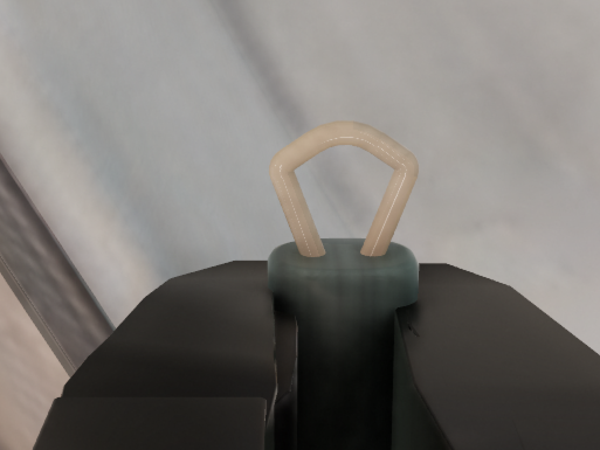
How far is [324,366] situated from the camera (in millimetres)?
113

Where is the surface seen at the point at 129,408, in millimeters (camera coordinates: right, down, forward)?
(-11, 12, 85)

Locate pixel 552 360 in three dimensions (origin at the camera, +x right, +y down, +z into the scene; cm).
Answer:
(1.9, 1.0, 9.9)

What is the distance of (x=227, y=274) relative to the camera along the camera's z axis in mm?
120

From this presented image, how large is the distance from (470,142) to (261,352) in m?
0.105

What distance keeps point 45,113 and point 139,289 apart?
0.024 meters

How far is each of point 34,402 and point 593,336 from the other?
91 mm

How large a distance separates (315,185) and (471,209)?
0.97 inches

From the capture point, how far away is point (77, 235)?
151 millimetres

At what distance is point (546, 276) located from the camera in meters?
0.199

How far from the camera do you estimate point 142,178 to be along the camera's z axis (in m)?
0.162

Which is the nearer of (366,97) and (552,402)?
(552,402)

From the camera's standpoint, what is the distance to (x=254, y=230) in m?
0.179

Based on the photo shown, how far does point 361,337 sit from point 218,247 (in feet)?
0.199

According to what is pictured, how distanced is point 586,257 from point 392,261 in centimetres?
9.0

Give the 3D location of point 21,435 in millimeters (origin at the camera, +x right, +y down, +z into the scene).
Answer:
(-33, 25, 153)

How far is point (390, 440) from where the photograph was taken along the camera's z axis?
0.116 m

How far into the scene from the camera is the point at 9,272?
145 millimetres

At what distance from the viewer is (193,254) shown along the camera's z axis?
0.539 ft

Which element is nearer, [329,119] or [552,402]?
[552,402]
